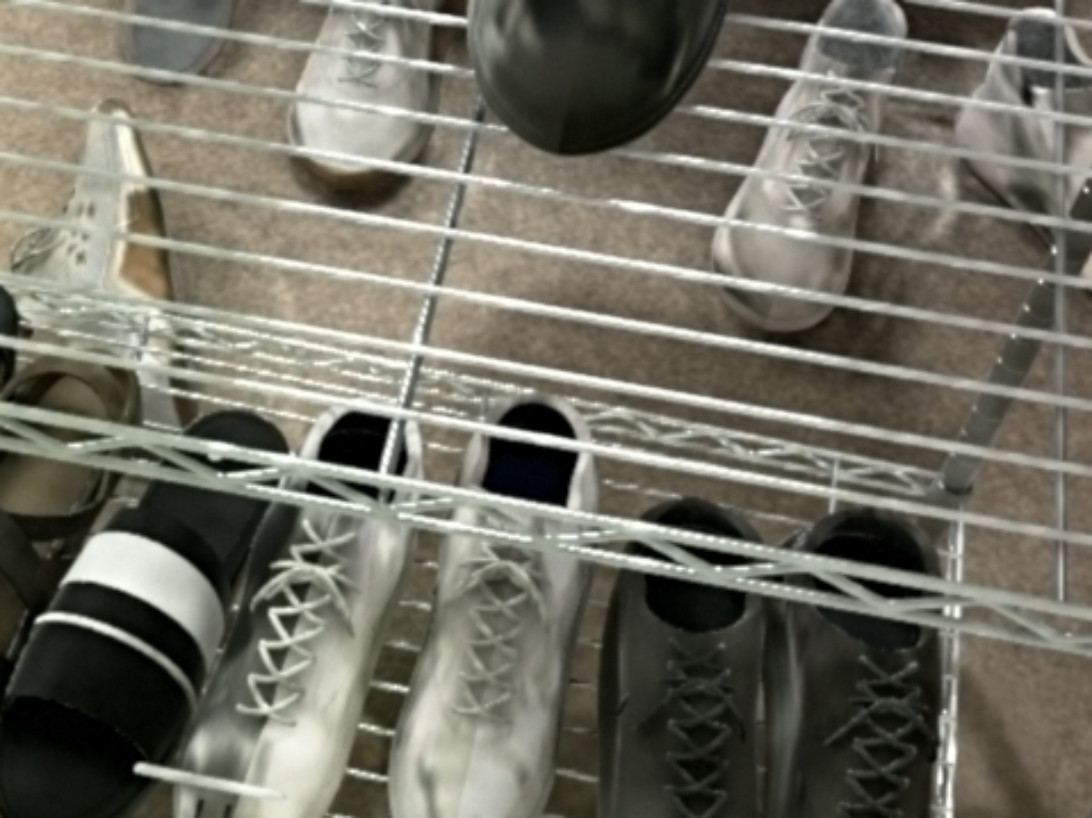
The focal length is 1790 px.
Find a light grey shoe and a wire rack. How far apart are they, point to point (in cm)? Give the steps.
Light grey shoe: at (470, 746), depth ≈ 100.5 cm
Wire rack: at (940, 504), depth ≈ 119.3 cm
Gap across the image ≈ 34.9 cm
Depth gap = 119.3 - 100.5 = 18.8 cm
Total distance = √(gap across the image² + depth gap²) = √(34.9² + 18.8²) = 39.6 cm
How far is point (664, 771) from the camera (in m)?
0.99
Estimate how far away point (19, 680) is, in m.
1.02
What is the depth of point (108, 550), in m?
1.03
